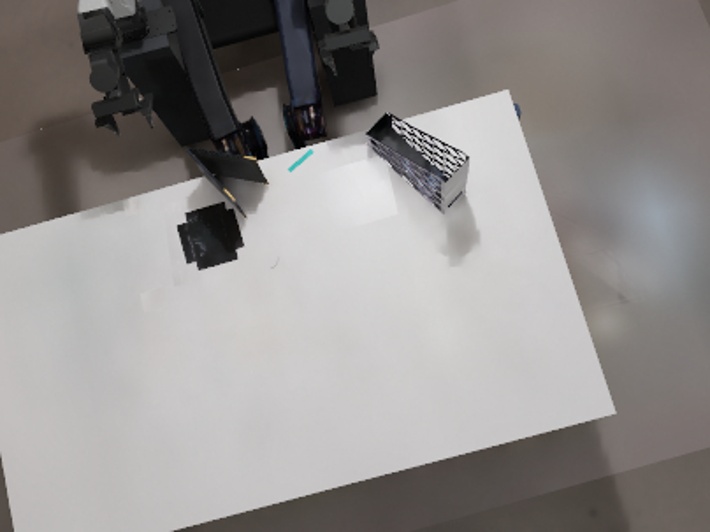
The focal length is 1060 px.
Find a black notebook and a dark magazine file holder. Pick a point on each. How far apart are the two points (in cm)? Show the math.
Black notebook: pixel (236, 165), depth ≈ 239.7 cm
Dark magazine file holder: pixel (383, 141), depth ≈ 250.0 cm
Gap across the image ≈ 34.8 cm
Depth gap = 250.0 − 239.7 = 10.3 cm
Total distance = √(gap across the image² + depth gap²) = √(34.8² + 10.3²) = 36.3 cm
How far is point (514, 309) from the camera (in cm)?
237.0
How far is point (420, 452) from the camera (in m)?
2.321
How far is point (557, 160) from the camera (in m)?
3.205
